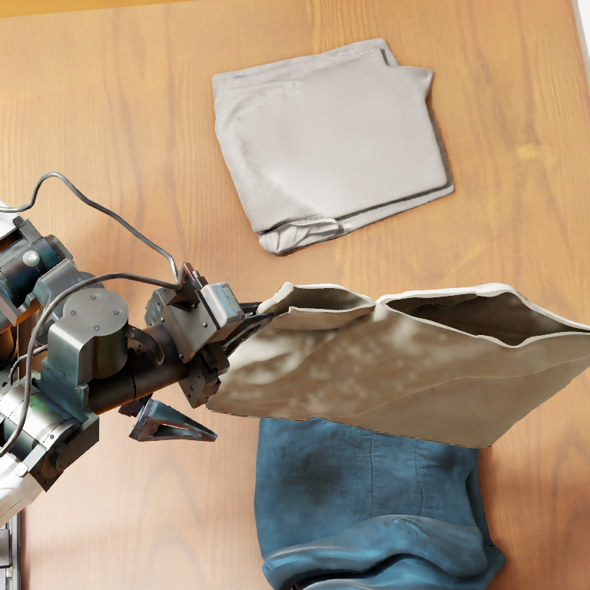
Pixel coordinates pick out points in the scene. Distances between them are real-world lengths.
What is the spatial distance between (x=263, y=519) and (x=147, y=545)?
13.9 cm

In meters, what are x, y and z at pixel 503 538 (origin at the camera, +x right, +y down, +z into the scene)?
(0.233, 0.271, 2.296)

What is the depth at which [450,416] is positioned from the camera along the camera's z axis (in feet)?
7.147

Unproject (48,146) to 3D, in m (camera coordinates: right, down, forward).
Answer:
(-0.314, -0.189, 2.614)

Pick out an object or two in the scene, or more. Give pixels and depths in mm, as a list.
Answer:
- grey folded garment [358,150]: 2574 mm
- khaki trousers [351,370]: 1996 mm

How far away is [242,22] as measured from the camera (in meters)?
2.718

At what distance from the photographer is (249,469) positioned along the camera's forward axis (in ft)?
7.716

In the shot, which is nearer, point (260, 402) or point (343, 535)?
point (260, 402)

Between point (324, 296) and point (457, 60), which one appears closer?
point (324, 296)

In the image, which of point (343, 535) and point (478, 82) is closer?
point (343, 535)

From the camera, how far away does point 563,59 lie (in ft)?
8.760

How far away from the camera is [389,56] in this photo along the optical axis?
2674mm

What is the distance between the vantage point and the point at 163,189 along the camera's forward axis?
8.438 ft

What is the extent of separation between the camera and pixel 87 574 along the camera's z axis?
228.4cm

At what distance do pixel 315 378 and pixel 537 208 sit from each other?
619 millimetres

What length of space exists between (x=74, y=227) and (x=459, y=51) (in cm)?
55.7

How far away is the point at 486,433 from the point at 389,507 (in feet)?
0.464

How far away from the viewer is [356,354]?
6.471 feet
